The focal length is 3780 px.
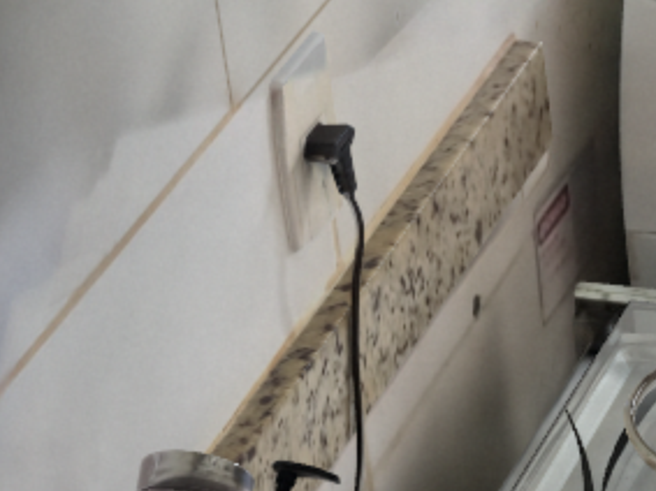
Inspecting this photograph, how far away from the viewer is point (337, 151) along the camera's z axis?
7.969 feet

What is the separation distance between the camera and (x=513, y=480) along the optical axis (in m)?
2.629

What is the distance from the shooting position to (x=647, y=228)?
9.555 feet

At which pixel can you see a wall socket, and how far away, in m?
(307, 195), 2.439 m

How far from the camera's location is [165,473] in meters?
2.139

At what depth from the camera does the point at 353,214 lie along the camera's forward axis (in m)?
2.456

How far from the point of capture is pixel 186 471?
2136 mm
